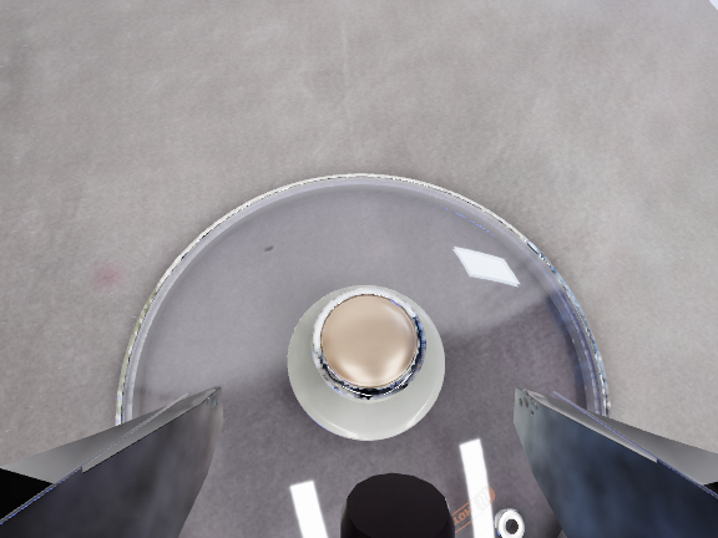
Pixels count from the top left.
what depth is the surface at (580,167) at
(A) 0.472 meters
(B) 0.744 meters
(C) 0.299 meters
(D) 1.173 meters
(C)
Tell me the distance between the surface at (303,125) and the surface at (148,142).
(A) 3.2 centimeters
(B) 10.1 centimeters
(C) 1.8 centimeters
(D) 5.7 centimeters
(B)
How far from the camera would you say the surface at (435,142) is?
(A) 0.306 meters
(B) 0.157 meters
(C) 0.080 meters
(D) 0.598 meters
(A)
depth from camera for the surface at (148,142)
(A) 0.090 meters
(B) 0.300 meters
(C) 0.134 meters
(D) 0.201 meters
(B)
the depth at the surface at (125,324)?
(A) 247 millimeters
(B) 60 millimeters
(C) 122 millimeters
(A)
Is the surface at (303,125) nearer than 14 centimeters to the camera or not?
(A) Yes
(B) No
(B)
